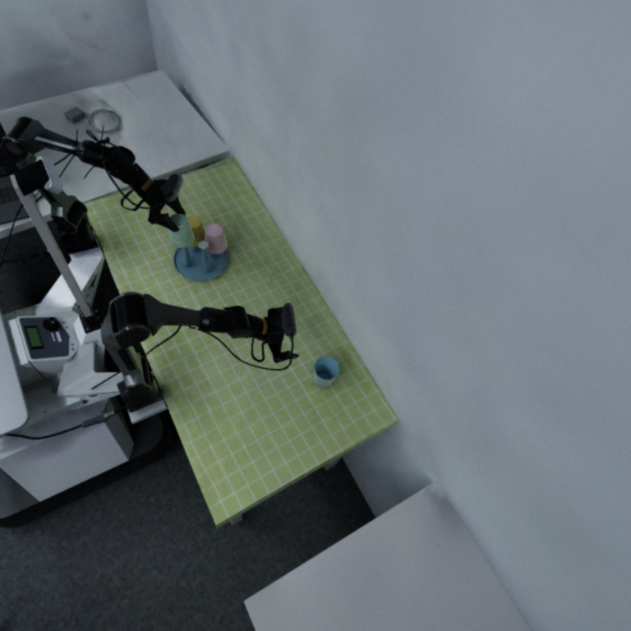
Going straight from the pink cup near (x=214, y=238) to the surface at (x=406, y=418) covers 0.82 metres.
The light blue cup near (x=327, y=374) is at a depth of 1.42 metres.
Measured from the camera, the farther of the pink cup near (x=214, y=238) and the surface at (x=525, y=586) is the pink cup near (x=214, y=238).
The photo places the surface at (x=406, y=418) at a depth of 1.34 metres.
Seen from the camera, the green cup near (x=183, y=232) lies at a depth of 1.36 metres.
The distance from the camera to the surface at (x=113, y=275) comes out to 1.50 metres.
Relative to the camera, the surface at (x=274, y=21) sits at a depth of 1.18 metres.
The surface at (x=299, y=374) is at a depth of 1.41 metres.
